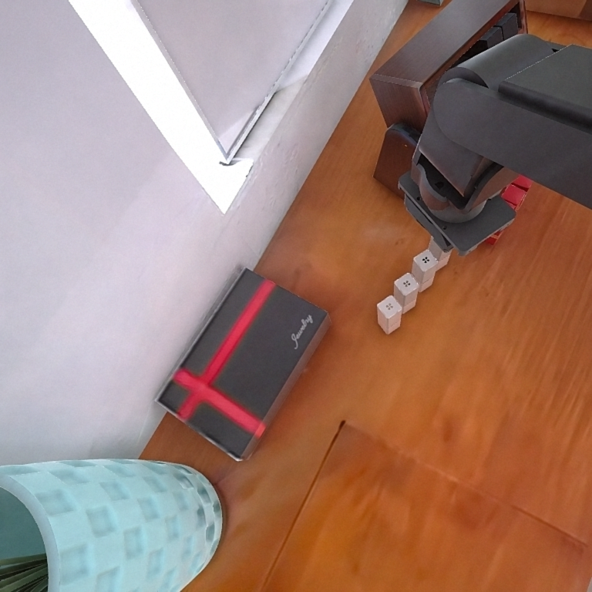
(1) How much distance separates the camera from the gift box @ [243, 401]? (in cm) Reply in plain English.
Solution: It's roughly 56.0 cm from the lens.
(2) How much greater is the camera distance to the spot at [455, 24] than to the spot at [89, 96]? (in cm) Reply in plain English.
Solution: Approximately 18.7 cm.
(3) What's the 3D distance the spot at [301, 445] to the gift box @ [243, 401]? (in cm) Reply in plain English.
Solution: Estimated: 9.5 cm.
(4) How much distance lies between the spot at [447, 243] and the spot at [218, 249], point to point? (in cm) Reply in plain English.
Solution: The distance is about 26.3 cm.
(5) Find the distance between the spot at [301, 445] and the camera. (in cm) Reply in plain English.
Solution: Its depth is about 58.3 cm.
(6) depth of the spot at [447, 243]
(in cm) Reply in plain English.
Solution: 46.5 cm from the camera.
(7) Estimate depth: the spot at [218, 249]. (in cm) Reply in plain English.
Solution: Looks like 56.5 cm.
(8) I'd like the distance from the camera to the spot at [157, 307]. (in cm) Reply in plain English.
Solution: About 50.9 cm.
